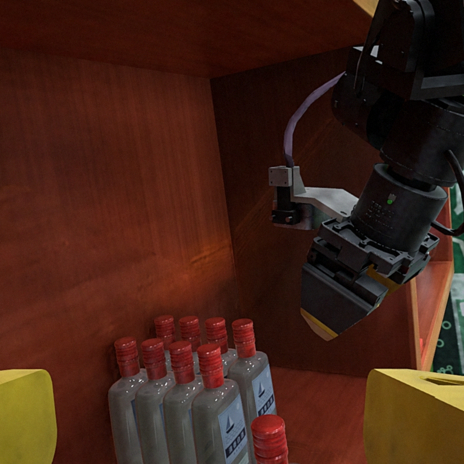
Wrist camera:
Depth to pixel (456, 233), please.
approx. 307 millimetres

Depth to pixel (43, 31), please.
approx. 366 millimetres

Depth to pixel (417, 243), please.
approx. 340 millimetres

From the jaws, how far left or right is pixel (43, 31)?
left: 146 millimetres

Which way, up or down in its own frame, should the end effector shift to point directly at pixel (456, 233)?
down

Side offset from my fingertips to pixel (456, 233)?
right: 153 millimetres

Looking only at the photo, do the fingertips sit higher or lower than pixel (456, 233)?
lower

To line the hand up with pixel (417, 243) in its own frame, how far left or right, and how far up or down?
right: 140 millimetres; down: 45 millimetres

